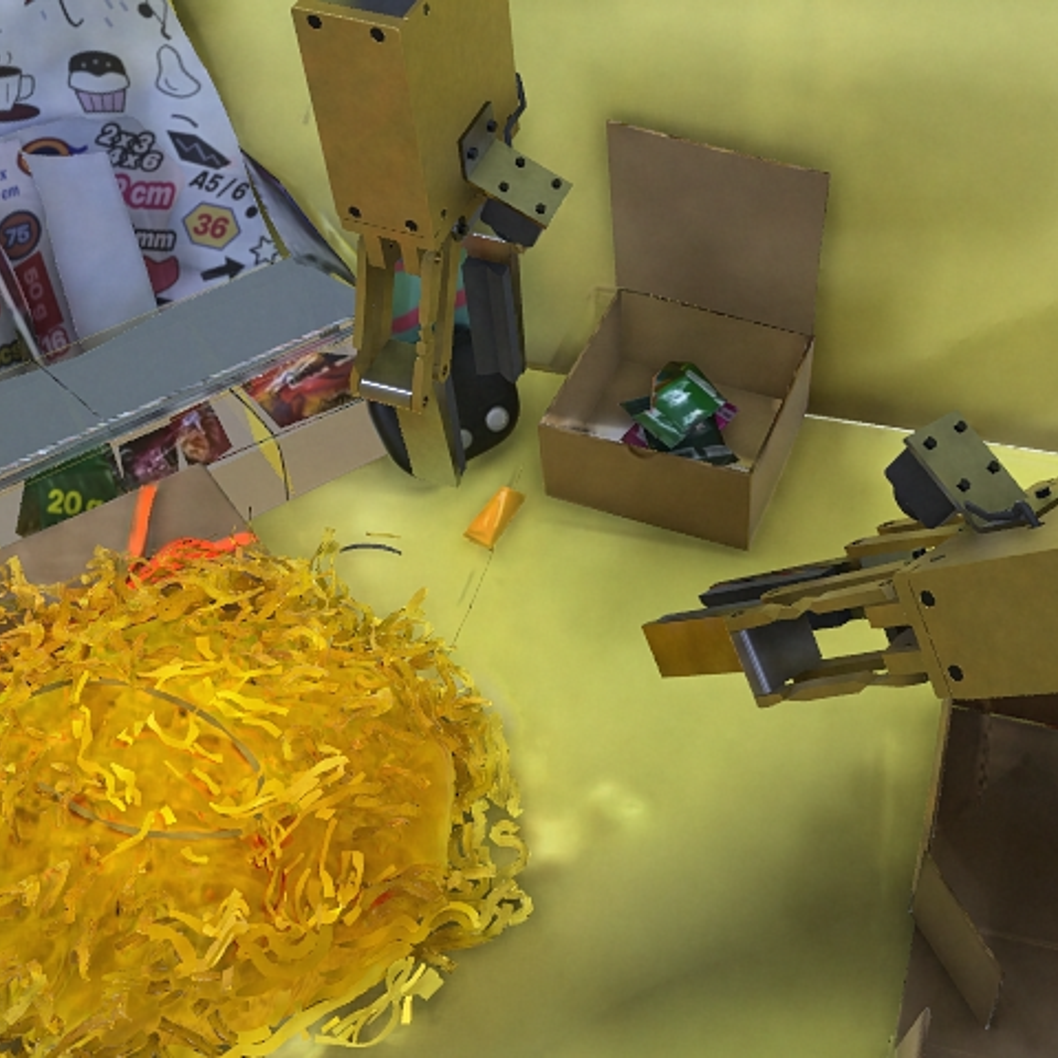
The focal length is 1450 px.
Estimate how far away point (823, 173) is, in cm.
67.0
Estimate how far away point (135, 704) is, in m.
0.56
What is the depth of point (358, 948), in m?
0.57
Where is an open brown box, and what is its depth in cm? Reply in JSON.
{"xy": [671, 217], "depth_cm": 72.1}
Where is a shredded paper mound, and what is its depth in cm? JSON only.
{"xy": [316, 940], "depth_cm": 52.4}
